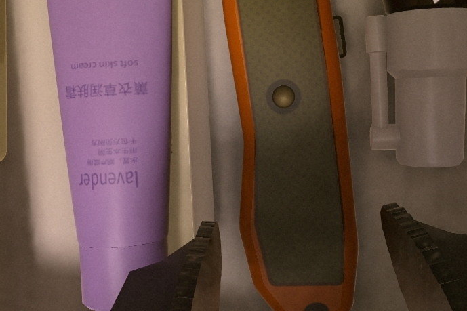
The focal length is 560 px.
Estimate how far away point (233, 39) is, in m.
0.15
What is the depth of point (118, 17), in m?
0.14
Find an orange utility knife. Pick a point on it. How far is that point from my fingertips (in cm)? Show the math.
Where the fingertips would meet: at (299, 232), depth ≈ 13.9 cm
Orange utility knife: at (299, 143), depth ≈ 15.4 cm
Ahead = object depth − fingertip depth = 15.4 − 13.9 = 1.5 cm
Right of the fingertips ≈ 0.1 cm
Down from the fingertips ≈ -2.2 cm
Straight-line distance = √(ahead² + right² + down²) = √(1.5² + 0.1² + (-2.2)²) = 2.7 cm
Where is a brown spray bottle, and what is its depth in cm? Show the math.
Position in the image: (379, 133)
Edge pixels: (379, 15), (385, 149)
Span in the image = √((385 − 379)² + (149 − 15)²) = 134 px
Actual span ≈ 3.6 cm
Distance from the camera = focal length × actual span ÷ span in the image = 560 × 3.6 ÷ 134 = 15.0 cm
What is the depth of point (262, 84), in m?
0.15
